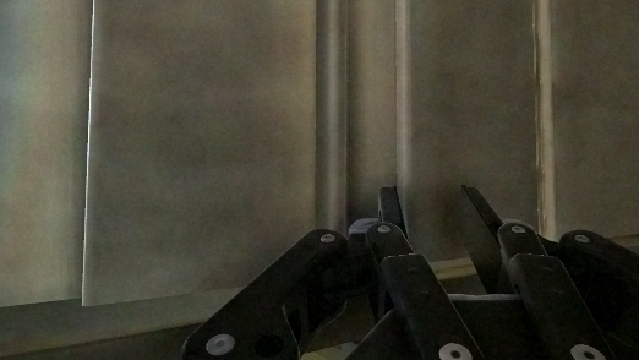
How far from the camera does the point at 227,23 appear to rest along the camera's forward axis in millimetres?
137

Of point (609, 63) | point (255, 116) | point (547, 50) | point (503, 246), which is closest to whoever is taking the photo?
point (503, 246)

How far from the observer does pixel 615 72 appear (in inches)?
12.23

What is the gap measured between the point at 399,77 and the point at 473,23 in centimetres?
6.0

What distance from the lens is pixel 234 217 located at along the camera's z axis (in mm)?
135

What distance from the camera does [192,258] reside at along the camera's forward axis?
12.7 cm

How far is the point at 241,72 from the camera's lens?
0.456 feet

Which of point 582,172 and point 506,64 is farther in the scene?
point 582,172

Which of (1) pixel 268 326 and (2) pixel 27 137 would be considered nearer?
(1) pixel 268 326

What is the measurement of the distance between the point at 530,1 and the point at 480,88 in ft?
0.273

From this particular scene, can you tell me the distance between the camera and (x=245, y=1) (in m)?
0.141

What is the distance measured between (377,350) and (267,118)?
0.092 m

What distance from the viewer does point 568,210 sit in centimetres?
25.6

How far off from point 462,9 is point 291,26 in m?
0.096

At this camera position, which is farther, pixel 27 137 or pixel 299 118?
pixel 299 118

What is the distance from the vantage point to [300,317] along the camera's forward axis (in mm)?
104

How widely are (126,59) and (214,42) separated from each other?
0.091ft

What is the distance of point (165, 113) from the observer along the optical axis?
12.6 centimetres

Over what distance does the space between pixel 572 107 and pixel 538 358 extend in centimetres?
25.9

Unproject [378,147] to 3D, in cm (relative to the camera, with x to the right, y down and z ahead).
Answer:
(2.8, -1.5, 17.4)

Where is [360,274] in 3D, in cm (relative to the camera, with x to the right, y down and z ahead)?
(1.4, 3.0, 12.1)

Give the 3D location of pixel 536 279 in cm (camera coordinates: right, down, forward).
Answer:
(5.3, 2.4, 8.6)

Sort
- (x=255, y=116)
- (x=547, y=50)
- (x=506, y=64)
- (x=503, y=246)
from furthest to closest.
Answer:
(x=547, y=50)
(x=506, y=64)
(x=255, y=116)
(x=503, y=246)
